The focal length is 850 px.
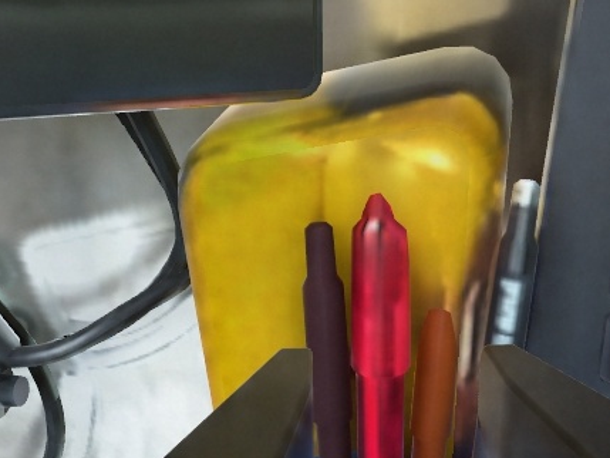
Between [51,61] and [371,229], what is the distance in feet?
0.209

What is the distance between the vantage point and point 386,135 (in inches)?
5.74

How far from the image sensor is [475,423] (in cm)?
17.3

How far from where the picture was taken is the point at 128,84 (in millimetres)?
118

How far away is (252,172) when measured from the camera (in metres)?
0.156

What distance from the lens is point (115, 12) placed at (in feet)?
0.375

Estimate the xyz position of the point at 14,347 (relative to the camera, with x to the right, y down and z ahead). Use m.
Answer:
(-0.067, 0.027, 0.200)

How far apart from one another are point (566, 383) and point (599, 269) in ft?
0.252

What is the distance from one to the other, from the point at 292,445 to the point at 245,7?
0.065 m

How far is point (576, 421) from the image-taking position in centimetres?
8.2

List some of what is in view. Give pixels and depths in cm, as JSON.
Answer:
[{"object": "dark purple pen", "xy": [339, 407], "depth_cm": 16.2}, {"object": "black pen", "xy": [504, 309], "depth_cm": 15.7}, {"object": "red pen", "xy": [387, 359], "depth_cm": 15.6}, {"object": "orange pen", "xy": [437, 430], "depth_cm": 16.6}]

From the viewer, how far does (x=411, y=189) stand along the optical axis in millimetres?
149

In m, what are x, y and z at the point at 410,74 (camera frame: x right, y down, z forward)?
(0.019, -0.028, 0.152)

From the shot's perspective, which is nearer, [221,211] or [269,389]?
[269,389]

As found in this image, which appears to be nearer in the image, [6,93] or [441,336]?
[6,93]

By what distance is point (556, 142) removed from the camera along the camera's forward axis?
157 mm

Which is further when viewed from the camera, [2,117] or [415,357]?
[415,357]

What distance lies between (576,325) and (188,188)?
0.081 meters
